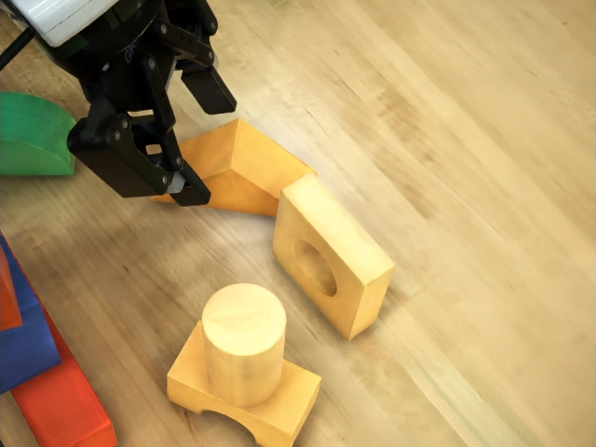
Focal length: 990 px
Tell me the distance from the camera to the wooden cylinder block near column 241, row 339. Report lengths in mm. -> Approximately 463 millimeters.
Looking at this photo, what's the depth of the spot at column 96, row 391 (mm)? -> Approximately 565 millimeters.
Tell me how far into the scene the spot at column 317, row 237 sits, measured from the camera. Report lengths in mm. -> Approximately 546 millimeters.
The orange arch block near column 192, row 371 is how far from the camera (mm)? -> Approximately 533 millimeters.
Give the depth of the spot at column 238, row 108 relative to the camera. Report lengths in mm. -> Approximately 673 millimeters.
How far does the camera sit from the spot at column 337, row 159 (mm)? -> Approximately 658 millimeters.
I'd like to know the distance between the orange arch block near column 192, row 371 and the spot at column 337, row 159. Report lengths in mm. -> Approximately 193 millimeters.
Looking at this photo, what's the depth of the spot at column 380, row 233 (mm)? -> Approximately 631 millimeters.
